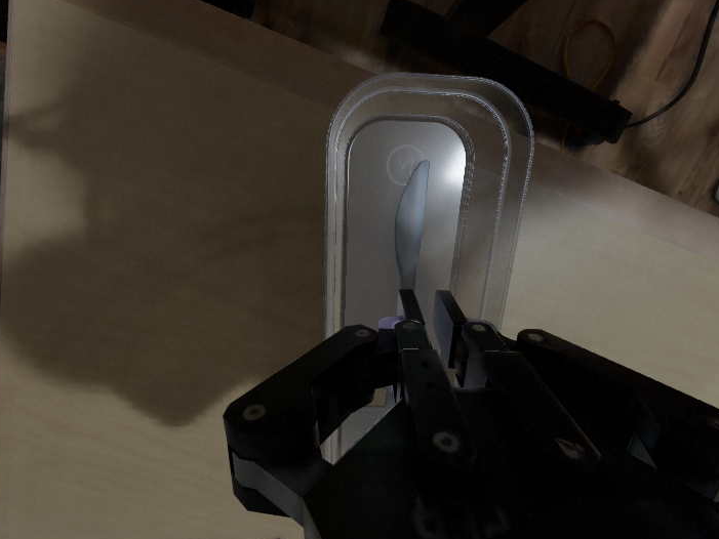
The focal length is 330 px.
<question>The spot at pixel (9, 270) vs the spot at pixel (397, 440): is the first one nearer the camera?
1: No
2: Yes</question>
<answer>1: No</answer>
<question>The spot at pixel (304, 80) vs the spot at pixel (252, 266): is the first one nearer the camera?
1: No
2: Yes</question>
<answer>2: Yes</answer>
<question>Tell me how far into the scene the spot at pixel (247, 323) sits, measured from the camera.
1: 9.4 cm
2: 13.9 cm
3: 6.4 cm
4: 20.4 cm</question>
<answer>4: 20.4 cm</answer>
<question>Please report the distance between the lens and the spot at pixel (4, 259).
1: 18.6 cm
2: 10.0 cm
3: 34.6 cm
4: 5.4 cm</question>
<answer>1: 18.6 cm</answer>
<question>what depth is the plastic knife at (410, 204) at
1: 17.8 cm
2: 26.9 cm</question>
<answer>1: 17.8 cm</answer>
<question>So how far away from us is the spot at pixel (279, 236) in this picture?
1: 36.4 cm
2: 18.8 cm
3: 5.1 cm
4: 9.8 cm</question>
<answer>2: 18.8 cm</answer>
